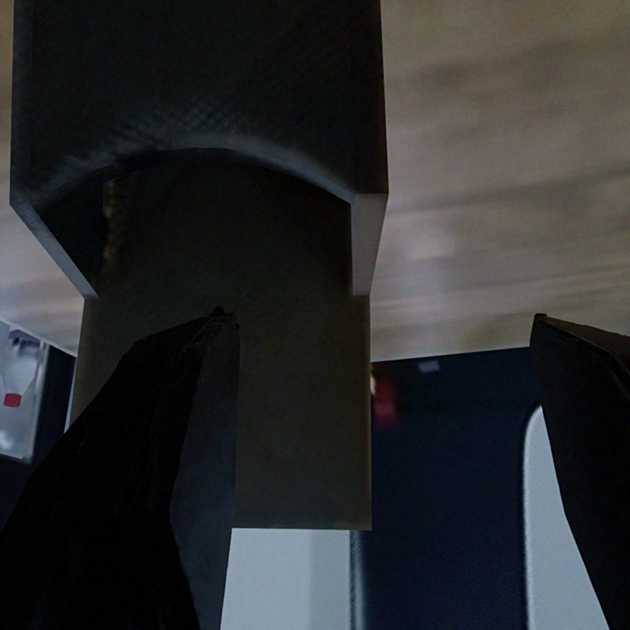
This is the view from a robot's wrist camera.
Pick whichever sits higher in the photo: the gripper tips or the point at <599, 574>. the gripper tips
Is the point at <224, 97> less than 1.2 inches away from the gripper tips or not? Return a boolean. false
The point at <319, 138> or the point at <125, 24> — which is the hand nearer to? the point at <319, 138>
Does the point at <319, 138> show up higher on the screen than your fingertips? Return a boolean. true
